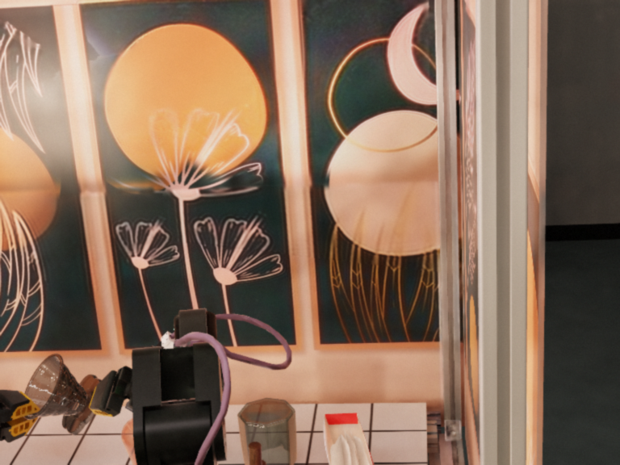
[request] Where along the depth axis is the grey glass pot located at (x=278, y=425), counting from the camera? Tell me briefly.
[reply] 1.70 m from the camera.
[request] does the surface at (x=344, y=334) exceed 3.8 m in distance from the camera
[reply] no
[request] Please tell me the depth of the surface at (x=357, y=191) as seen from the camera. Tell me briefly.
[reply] 1.81 m.
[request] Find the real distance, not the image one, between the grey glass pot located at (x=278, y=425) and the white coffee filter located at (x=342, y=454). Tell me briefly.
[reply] Around 0.12 m.
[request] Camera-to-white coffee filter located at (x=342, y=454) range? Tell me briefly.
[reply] I'd say 1.64 m.
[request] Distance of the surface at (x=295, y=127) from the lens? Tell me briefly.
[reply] About 1.78 m.
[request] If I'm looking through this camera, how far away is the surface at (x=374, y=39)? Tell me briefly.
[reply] The camera is 1.72 m from the surface at (x=374, y=39).
